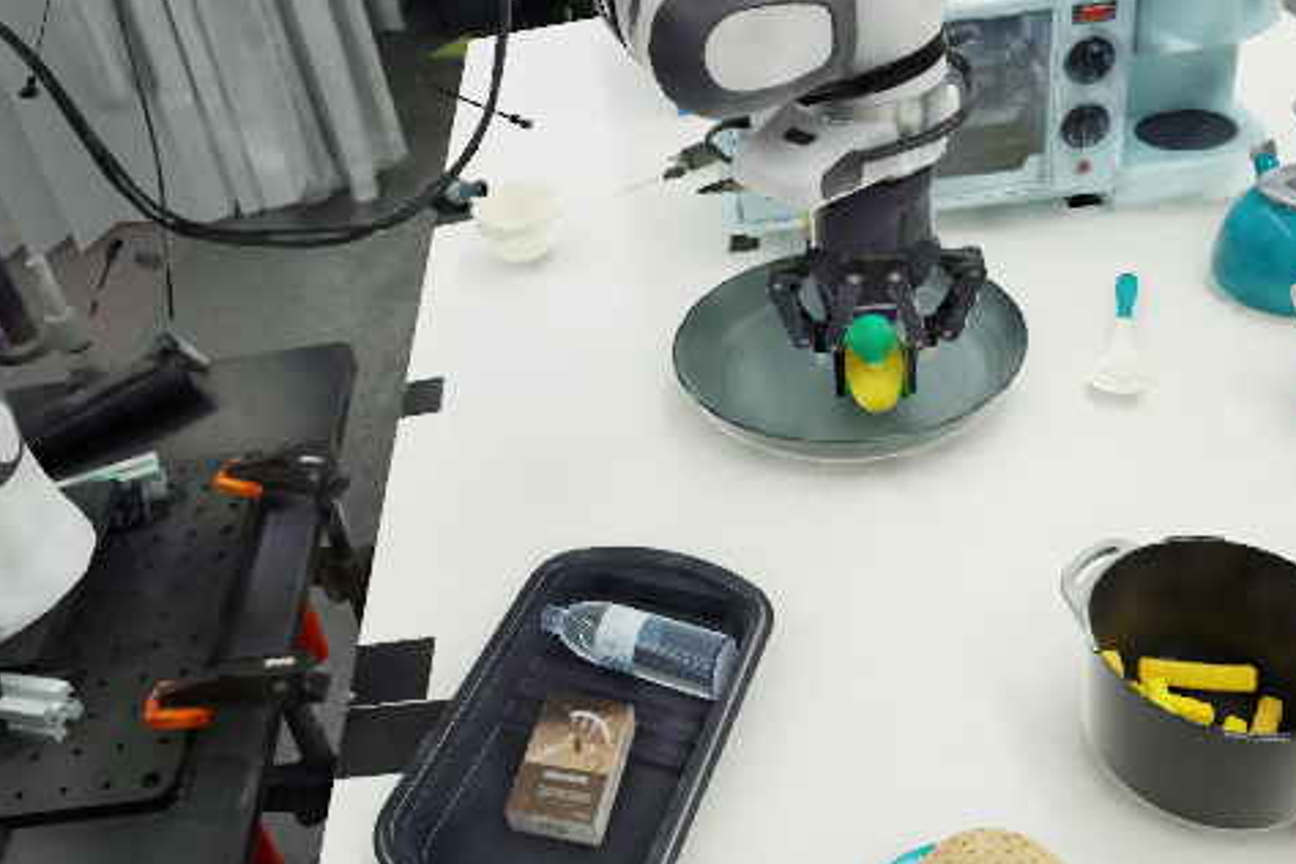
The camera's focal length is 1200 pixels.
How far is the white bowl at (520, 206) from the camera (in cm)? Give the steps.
Physical span: about 7.9 cm
Edge pixels: (473, 210), (557, 210)
Span in the image = 557 - 473 = 84 px
Depth = focal length * physical span / span in the image = 1200 * 7.9 / 84 = 112.9 cm
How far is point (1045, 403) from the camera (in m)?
0.829
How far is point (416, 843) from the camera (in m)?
0.623
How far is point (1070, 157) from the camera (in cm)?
97.6
